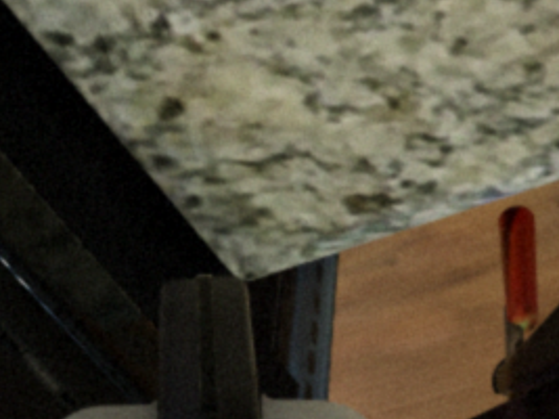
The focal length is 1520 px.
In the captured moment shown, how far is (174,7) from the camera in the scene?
0.37 metres

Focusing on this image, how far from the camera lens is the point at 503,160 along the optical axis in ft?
1.30

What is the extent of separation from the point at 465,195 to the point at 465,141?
0.02 metres

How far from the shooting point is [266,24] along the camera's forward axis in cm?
37.3

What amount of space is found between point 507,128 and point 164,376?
23.2 centimetres

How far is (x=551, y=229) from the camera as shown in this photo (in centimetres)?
159.9

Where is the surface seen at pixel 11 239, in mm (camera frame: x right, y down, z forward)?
(-62, 7, 353)

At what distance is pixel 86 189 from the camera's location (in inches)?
15.54

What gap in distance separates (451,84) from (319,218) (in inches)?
2.33

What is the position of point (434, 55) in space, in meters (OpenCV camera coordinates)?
(0.038, -0.038, 0.375)

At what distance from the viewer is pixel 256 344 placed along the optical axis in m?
0.45

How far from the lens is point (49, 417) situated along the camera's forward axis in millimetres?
402

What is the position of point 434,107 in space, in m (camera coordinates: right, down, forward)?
(0.039, -0.026, 0.387)

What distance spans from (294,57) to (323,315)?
15.1 cm

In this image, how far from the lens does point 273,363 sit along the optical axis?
1.503 ft

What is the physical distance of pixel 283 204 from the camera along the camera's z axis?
0.41m
